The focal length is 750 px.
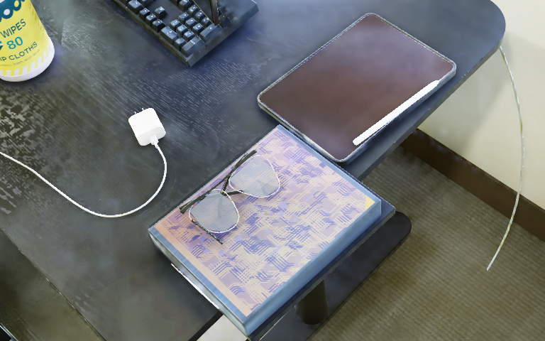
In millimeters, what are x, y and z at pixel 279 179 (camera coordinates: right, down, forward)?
(9, 12, 1008)

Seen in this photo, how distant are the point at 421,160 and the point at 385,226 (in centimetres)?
24.3

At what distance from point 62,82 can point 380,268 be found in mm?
888

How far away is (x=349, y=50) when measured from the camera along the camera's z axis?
1.177 m

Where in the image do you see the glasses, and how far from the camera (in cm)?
(257, 175), 99.2 cm

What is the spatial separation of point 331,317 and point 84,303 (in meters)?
0.809

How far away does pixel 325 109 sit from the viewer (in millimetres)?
1115

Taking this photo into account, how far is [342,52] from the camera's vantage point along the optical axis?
1.177 meters

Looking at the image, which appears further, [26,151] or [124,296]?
[26,151]

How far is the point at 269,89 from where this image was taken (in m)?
1.151

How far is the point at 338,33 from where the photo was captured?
121.9 cm

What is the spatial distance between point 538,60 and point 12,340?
124.9 centimetres

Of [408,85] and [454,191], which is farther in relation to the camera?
[454,191]

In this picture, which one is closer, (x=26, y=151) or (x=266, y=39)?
(x=26, y=151)

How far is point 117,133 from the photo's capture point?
115.6 cm

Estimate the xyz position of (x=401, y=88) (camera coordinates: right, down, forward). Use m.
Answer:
(0.192, -0.122, 1.120)

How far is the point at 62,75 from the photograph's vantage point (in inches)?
48.96

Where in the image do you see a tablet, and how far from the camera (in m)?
(318,108), 1.118 m

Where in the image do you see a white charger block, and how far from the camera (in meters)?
[150,125], 1.120 meters

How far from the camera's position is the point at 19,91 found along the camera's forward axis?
4.049 feet
